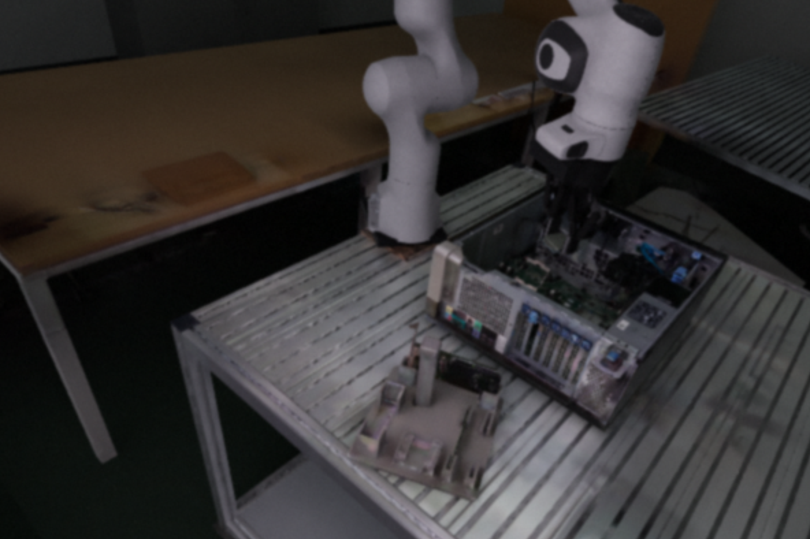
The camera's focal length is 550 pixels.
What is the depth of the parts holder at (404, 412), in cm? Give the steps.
Actual size ≈ 20.7 cm
Opposite edges: (377, 394), (495, 434)
Apparent size = sqrt((495 - 377)^2 + (434 - 394)^2) = 125 px
Distance = focal length * actual size / apparent size = 550 * 20.7 / 125 = 91.1 cm
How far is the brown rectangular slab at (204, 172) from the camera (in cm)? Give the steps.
Actual size ≈ 26.2 cm
Opposite edges: (156, 185), (240, 163)
Apparent size = sqrt((240 - 156)^2 + (185 - 163)^2) = 87 px
Distance = focal length * actual size / apparent size = 550 * 26.2 / 87 = 165.6 cm
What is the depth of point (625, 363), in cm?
87.7
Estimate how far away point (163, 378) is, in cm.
199.6
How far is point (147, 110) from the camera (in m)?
1.91
